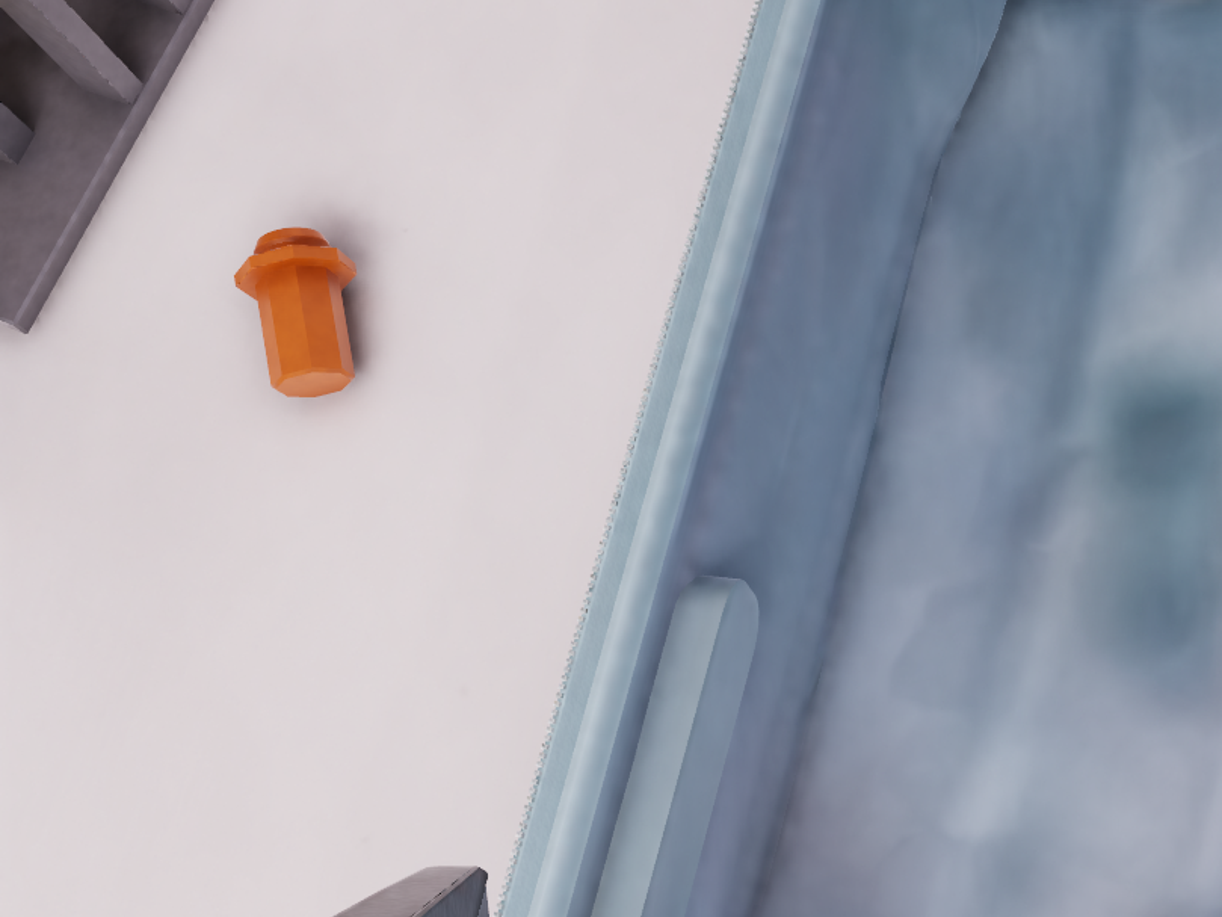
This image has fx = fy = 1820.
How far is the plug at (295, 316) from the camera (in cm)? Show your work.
Physical span ≈ 4.9 cm
Endpoints: (295, 226), (295, 397)
Span in the image = 397 - 226 = 171 px
Depth = focal length · physical span / span in the image = 1820 · 4.9 / 171 = 52.2 cm
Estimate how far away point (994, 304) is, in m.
0.486
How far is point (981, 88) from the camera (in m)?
0.500
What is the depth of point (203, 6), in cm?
58.0
